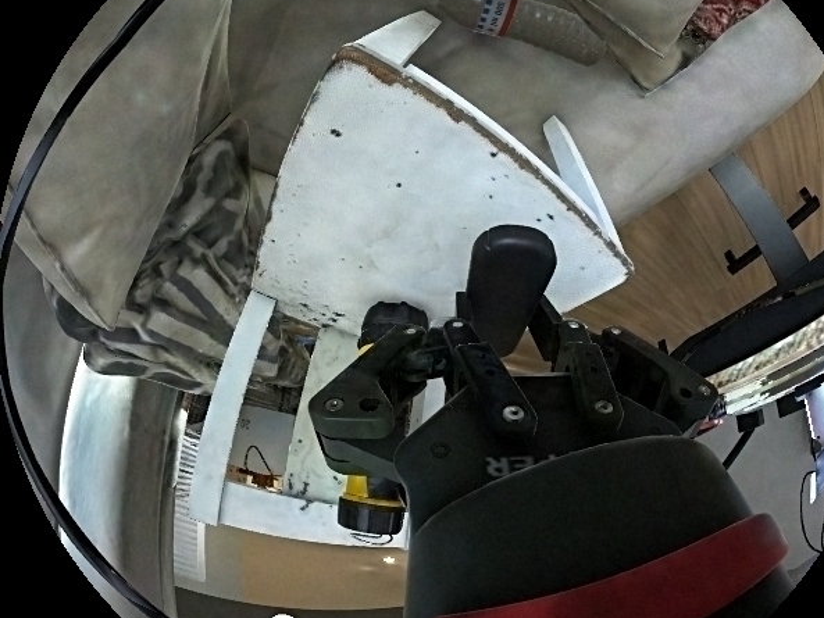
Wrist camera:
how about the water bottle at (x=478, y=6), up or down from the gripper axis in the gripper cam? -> up
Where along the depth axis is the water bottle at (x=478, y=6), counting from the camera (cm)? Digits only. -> 22.2
